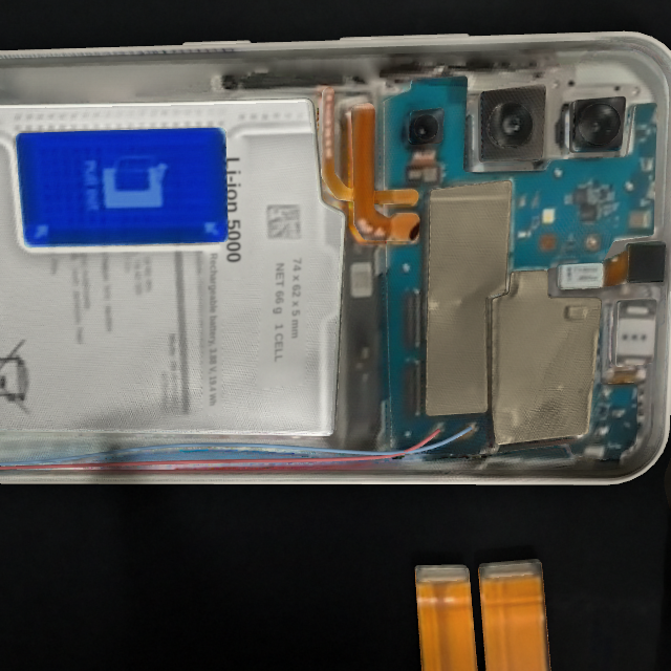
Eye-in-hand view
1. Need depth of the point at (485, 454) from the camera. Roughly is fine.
14 centimeters
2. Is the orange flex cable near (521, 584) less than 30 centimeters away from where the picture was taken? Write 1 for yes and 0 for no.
1
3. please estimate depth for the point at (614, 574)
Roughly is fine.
15 centimeters
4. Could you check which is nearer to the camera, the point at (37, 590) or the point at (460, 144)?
The point at (460, 144)
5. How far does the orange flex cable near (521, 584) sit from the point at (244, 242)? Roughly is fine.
8 centimeters
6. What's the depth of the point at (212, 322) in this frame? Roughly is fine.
14 centimeters
